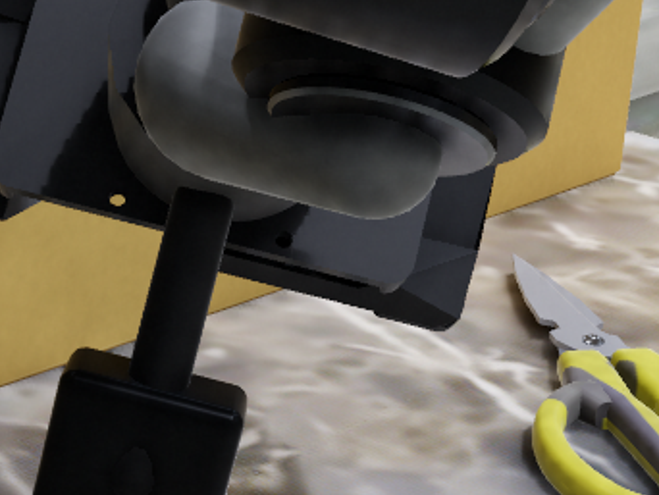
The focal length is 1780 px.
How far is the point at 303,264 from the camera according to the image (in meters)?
0.418

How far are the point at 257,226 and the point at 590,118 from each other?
0.411 meters

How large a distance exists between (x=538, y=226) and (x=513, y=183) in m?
0.022

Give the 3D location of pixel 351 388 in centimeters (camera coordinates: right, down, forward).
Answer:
(0.7, 4.8, 60.6)

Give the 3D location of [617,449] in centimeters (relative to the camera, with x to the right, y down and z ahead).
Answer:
(9.2, 6.5, 57.7)

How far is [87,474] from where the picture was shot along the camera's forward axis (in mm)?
389

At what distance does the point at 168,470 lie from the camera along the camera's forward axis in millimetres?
389

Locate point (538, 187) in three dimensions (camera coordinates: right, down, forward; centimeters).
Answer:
(9.1, -2.6, 78.7)

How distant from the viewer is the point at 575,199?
2.626ft

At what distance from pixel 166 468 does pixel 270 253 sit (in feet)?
0.191

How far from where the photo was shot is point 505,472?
55.7 centimetres

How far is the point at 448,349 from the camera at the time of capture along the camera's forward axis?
0.641 meters

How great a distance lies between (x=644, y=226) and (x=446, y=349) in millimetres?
168

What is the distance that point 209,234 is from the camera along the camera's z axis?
1.279ft

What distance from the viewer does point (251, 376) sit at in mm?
609

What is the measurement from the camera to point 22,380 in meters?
0.594
